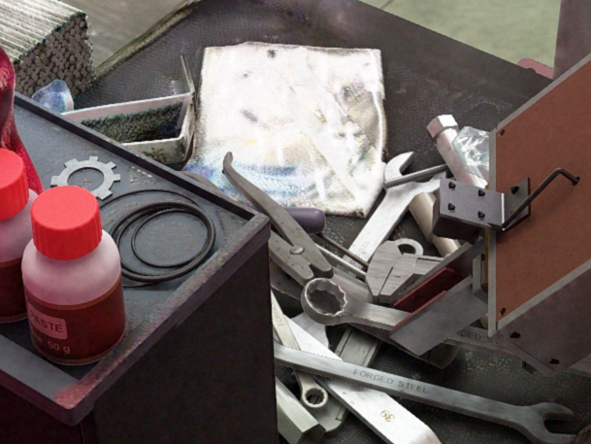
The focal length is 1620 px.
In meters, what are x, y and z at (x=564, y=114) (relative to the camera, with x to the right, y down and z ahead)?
(0.139, -0.056, 0.838)

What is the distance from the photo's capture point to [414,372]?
0.935 metres

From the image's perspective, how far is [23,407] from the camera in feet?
2.275

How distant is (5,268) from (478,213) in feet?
0.877

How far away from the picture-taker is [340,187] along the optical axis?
104.1cm

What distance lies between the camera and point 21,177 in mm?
649

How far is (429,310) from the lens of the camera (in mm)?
865

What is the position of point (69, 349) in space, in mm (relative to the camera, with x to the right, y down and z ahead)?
(-91, 51, 656)

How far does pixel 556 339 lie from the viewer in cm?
78.2

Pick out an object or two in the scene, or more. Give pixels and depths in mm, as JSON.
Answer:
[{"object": "black sealing rings", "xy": [170, 275], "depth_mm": 695}, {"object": "paste bottle", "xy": [93, 299], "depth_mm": 642}, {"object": "long pliers", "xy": [299, 256], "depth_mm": 943}, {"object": "slim combination wrench", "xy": [534, 426], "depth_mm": 892}]

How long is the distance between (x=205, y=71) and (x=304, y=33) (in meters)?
0.085

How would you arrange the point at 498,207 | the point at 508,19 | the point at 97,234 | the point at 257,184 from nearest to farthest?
the point at 97,234 → the point at 498,207 → the point at 257,184 → the point at 508,19

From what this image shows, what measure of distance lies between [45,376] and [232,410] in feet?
0.434

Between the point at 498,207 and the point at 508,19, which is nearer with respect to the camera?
the point at 498,207

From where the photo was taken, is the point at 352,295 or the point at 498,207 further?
the point at 352,295

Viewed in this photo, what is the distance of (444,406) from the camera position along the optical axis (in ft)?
2.950

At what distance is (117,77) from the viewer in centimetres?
112.6

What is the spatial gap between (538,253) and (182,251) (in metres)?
0.184
